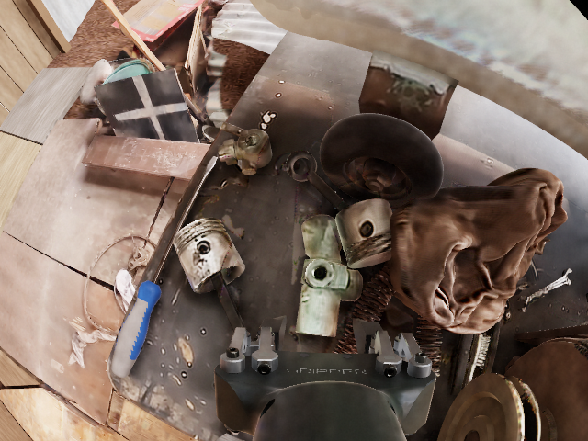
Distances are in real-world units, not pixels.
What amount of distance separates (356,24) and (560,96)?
14.6 centimetres

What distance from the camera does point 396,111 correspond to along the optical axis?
0.741 ft

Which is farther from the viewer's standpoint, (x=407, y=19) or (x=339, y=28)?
(x=339, y=28)

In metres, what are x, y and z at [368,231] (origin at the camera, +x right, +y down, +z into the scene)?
(0.061, 0.009, 0.241)

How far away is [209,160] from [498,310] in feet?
1.039

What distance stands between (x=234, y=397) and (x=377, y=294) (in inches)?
7.10

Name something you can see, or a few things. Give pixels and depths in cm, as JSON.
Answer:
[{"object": "rusty ribbed tube", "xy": [371, 296], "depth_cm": 25.3}, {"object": "green valve fitting", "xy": [338, 286], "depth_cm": 24.9}, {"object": "brown rag", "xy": [474, 241], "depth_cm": 19.0}, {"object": "blue handled screwdriver", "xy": [129, 339], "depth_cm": 24.0}, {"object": "silver piston", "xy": [206, 272], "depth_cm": 23.5}]

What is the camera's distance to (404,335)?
0.455ft

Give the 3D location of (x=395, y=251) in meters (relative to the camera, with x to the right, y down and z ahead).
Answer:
(0.078, 0.024, 0.224)

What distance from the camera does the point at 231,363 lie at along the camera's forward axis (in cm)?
10.8

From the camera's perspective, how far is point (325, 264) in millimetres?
246

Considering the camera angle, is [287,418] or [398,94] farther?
[398,94]

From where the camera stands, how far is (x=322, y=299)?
23.9cm

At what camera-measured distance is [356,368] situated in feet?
0.384

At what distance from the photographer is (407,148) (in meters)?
0.203

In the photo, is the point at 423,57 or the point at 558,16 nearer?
the point at 558,16

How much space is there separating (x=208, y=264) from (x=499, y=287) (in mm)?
231

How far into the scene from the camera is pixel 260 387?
100 millimetres
